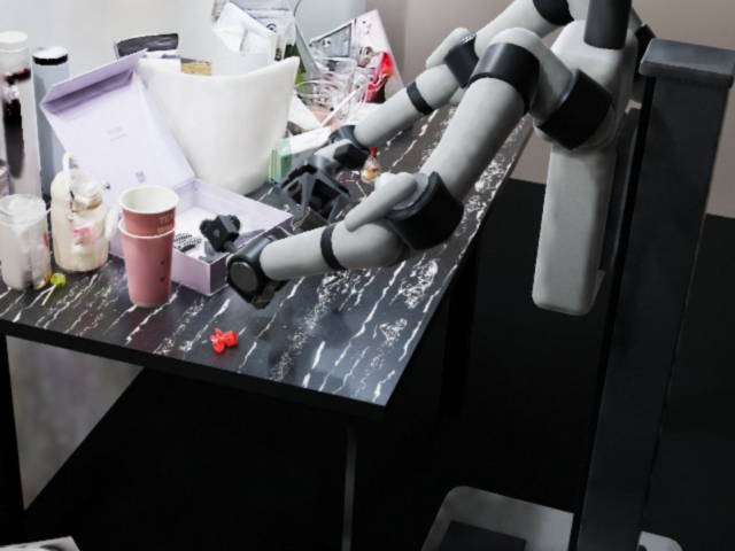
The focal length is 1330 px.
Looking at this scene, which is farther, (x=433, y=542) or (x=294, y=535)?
(x=294, y=535)

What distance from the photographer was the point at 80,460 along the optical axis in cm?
294.5

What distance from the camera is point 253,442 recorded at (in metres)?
3.032

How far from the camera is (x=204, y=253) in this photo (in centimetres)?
227.7

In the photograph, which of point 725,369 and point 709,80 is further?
point 725,369

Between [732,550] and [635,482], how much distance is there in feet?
2.453

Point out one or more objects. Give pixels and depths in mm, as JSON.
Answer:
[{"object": "white curved panel", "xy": [227, 115], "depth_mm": 2358}, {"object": "printed pink paper cup", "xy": [149, 212], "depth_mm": 2021}, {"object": "whitish plastic cup", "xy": [28, 248], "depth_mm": 2109}, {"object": "cream bottle", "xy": [86, 245], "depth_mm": 2168}]

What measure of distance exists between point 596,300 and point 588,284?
1688mm

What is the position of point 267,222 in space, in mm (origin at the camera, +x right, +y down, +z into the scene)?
(-177, -94, 2335)

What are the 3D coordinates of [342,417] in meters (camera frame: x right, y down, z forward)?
(-0.038, 0.220, 2.058)

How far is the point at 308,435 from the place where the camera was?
306.5 cm

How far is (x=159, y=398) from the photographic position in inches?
124.35

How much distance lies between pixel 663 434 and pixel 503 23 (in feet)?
4.473

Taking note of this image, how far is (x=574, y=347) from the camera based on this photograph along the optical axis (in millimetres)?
3443

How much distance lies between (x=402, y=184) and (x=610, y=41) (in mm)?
431

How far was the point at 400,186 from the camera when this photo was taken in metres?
1.634

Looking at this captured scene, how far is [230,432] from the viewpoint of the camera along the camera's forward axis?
3061mm

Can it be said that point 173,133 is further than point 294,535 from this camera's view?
No
